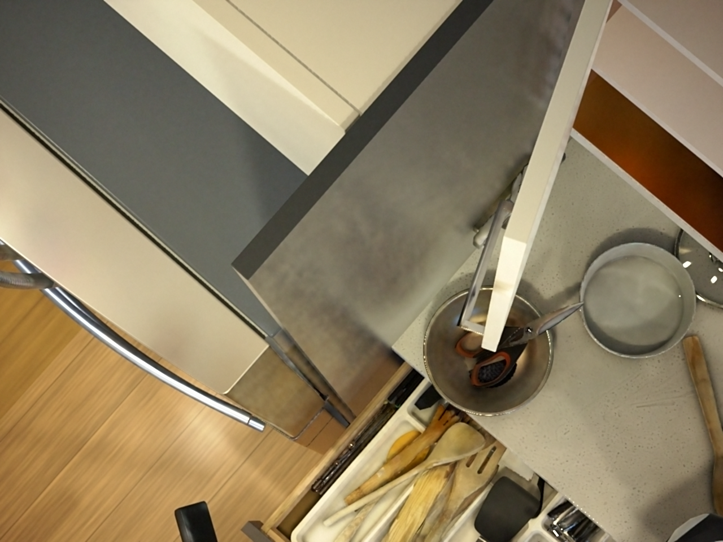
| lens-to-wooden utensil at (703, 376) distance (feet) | 9 |
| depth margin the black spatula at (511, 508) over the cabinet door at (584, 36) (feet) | 5 |
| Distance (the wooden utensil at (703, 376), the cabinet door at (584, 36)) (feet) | 5 |
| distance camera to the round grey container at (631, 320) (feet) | 9 |
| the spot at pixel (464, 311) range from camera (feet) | 7 |
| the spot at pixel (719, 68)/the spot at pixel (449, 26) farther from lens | spot at pixel (719, 68) |
